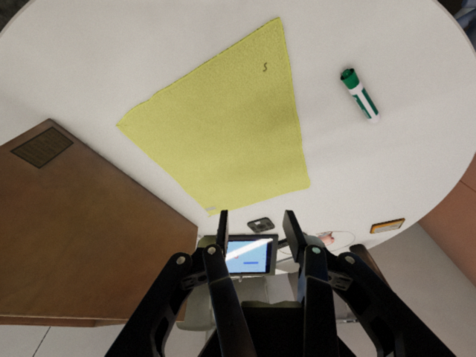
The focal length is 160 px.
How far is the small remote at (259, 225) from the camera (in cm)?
57.0
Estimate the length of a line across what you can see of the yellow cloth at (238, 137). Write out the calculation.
True size ≈ 34.8 cm
Endpoints: (195, 68), (276, 196)
Apparent size = sqrt((276 - 195)^2 + (196 - 68)^2) = 151 px
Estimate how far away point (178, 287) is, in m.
0.102
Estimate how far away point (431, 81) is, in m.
0.260
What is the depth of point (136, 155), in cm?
35.0
